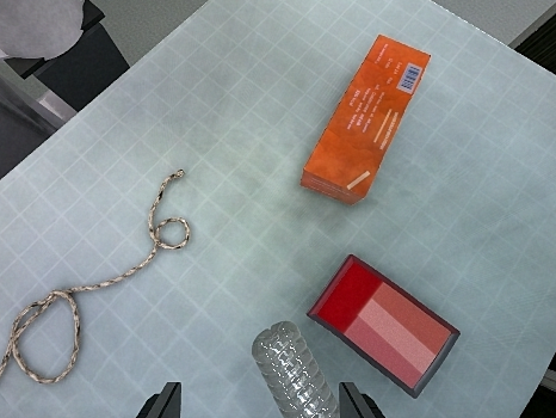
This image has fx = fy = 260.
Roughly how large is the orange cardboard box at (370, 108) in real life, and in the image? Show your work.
Real size ~ 23.7 cm
Edges: (327, 195), (403, 44)
Apparent size = sqrt((403 - 327)**2 + (195 - 44)**2) = 169 px
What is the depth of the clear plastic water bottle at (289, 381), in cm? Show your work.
Real size ~ 5.8 cm
Edges: (269, 391), (318, 367)
Apparent size = sqrt((318 - 269)**2 + (391 - 367)**2) = 55 px
Depth = focal length * real size / apparent size = 260 * 5.8 / 55 = 27.4 cm
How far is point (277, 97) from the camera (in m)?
0.401
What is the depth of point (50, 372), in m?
0.320
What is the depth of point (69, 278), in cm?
34.5
